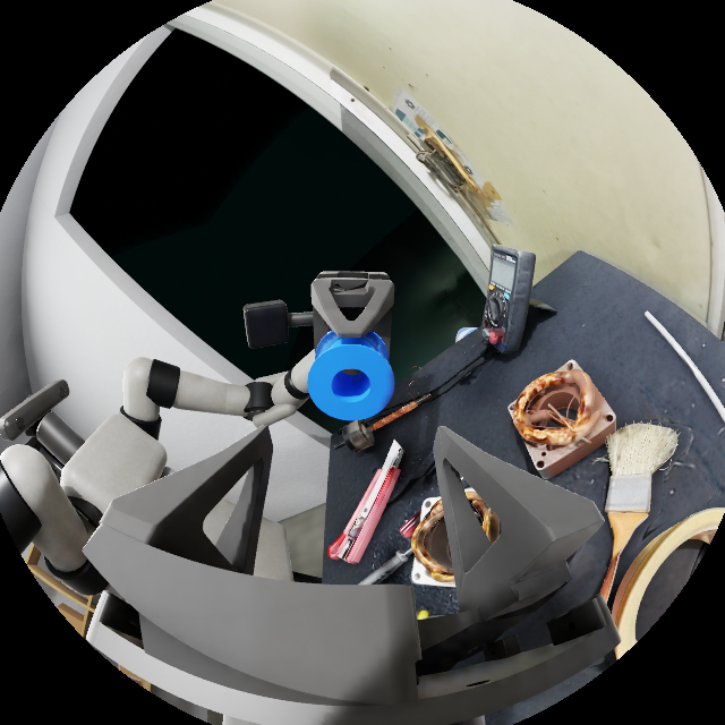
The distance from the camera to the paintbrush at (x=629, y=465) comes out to 119 mm.
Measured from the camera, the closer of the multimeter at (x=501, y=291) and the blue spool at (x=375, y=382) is the blue spool.
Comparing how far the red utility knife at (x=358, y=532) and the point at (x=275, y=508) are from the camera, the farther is the point at (x=275, y=508).
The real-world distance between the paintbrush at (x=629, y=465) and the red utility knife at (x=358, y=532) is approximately 285 mm.
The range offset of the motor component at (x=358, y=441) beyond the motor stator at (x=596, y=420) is 218 mm.
